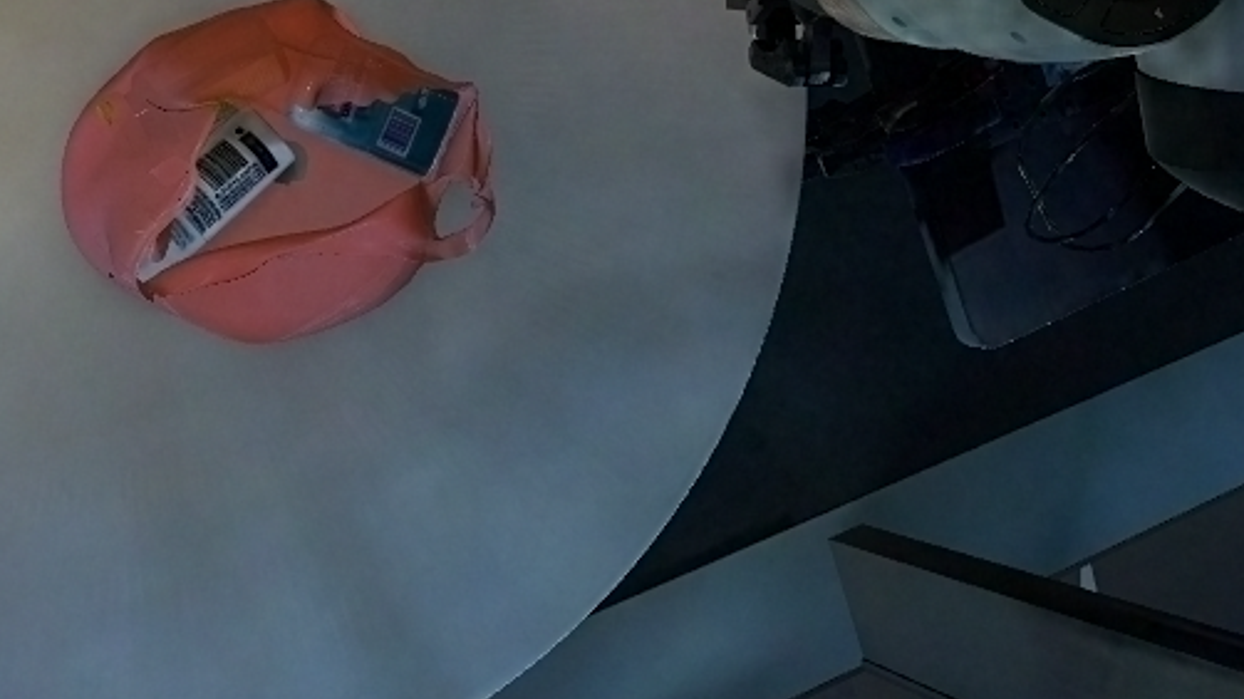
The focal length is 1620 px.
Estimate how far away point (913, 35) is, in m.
0.597
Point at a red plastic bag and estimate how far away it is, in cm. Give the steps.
Pixel: (231, 288)
Edges: (71, 238), (478, 103)
Span in pixels = sqrt((478 - 71)^2 + (238 - 103)^2) = 429 px
Actual span ≈ 25.7 cm
Distance = focal length * actual span / span in pixels = 1620 * 25.7 / 429 = 97.0 cm
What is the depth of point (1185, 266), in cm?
251.0
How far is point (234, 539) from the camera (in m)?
0.982
